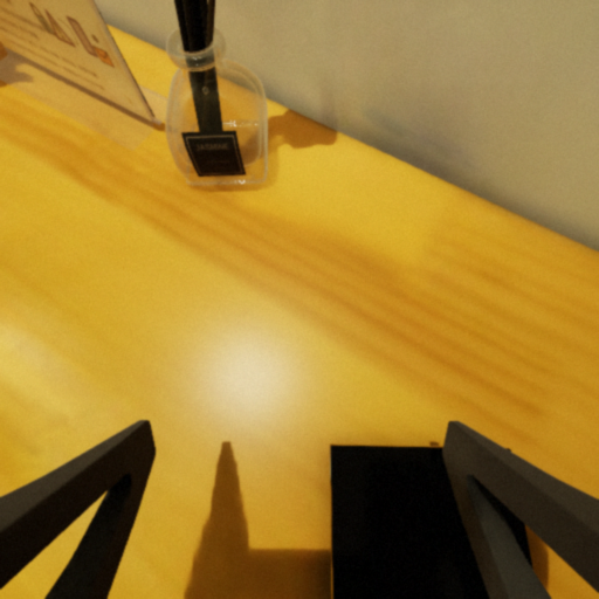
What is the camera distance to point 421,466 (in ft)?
0.472

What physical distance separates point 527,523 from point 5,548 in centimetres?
9.6

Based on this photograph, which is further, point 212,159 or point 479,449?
point 212,159

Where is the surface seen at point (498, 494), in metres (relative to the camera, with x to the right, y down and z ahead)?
(0.047, 0.045, 0.077)

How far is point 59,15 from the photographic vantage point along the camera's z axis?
0.600 feet

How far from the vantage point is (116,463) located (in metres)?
0.084

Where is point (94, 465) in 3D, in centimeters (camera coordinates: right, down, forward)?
(-4.7, 3.8, 7.6)

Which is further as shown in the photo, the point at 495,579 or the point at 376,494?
the point at 376,494

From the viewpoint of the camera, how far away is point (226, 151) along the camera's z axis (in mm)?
183

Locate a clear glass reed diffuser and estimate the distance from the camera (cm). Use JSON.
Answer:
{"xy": [217, 124], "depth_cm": 17.2}

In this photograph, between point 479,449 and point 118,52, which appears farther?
point 118,52

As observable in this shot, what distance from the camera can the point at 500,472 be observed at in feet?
0.252

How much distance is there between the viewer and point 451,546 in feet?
0.438

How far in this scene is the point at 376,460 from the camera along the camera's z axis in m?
0.145

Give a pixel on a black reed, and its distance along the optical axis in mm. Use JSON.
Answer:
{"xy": [180, 15], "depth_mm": 148}

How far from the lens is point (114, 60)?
0.619 ft

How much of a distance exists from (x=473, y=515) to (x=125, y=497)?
0.093 metres

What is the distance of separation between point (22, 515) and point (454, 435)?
0.103m

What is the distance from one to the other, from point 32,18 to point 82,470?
10.58 inches
